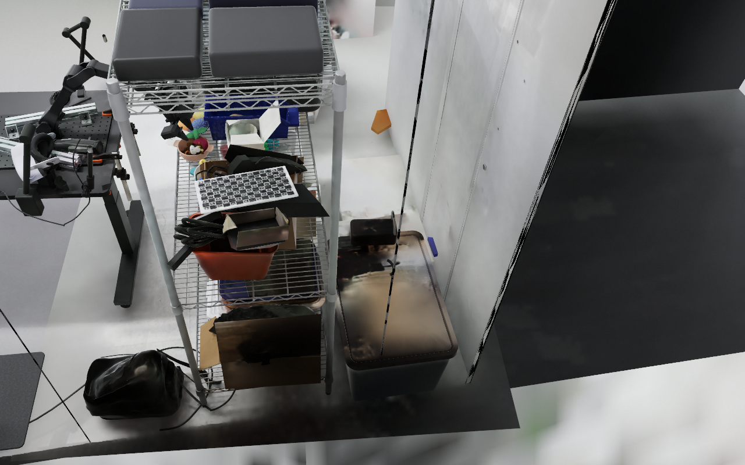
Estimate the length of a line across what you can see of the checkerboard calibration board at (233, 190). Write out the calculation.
True size: about 29.6 cm
Edge pixels: (197, 197), (291, 180)
Apparent size = sqrt((291 - 197)^2 + (197 - 180)^2) = 96 px
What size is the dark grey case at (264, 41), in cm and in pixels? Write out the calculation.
True size: about 25.5 cm
Edge pixels: (209, 42), (321, 40)
Apparent size = sqrt((321 - 209)^2 + (42 - 40)^2) = 112 px
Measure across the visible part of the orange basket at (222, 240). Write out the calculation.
True size: about 30.6 cm
Edge pixels: (181, 249), (283, 242)
Apparent size = sqrt((283 - 181)^2 + (249 - 242)^2) = 102 px
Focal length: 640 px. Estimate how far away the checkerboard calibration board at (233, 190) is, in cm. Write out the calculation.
Distance = focal length * true size / apparent size = 640 * 29.6 / 96 = 197.3 cm
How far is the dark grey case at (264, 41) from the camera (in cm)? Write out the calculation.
Distance = focal length * true size / apparent size = 640 * 25.5 / 112 = 145.7 cm
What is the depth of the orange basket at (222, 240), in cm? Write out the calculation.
Distance = focal length * true size / apparent size = 640 * 30.6 / 102 = 192.0 cm
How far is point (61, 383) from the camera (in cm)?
266.0
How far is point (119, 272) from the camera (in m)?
2.922
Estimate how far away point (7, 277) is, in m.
2.977
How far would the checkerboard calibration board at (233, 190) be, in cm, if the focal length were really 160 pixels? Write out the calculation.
Distance = focal length * true size / apparent size = 160 * 29.6 / 96 = 49.3 cm
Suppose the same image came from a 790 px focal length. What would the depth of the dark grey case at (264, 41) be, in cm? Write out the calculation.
Distance = focal length * true size / apparent size = 790 * 25.5 / 112 = 179.9 cm
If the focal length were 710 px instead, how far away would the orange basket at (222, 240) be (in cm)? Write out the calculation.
Distance = focal length * true size / apparent size = 710 * 30.6 / 102 = 213.0 cm
